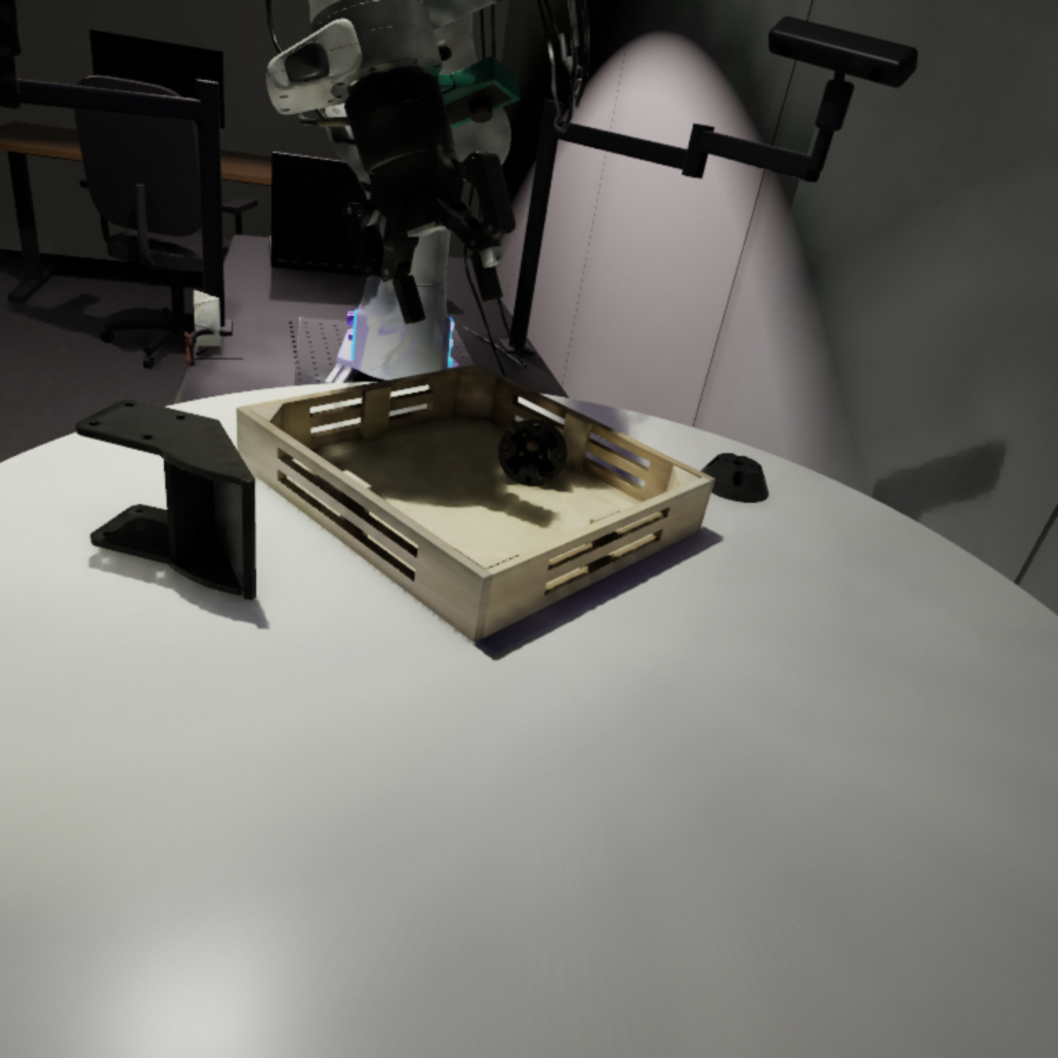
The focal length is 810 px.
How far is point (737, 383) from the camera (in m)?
2.10
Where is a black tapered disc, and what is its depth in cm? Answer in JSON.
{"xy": [741, 481], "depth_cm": 79.9}
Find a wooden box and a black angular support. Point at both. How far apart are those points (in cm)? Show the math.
Wooden box: pixel (495, 566), depth ≈ 52.8 cm
Black angular support: pixel (223, 533), depth ≈ 56.8 cm
Offset in the image plane ≈ 19.2 cm
Depth offset = 56.8 - 52.8 = 4.0 cm
Total distance = √(offset in the image plane² + depth offset²) = √(19.2² + 4.0²) = 19.6 cm
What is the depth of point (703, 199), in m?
2.31
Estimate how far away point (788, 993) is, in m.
0.36
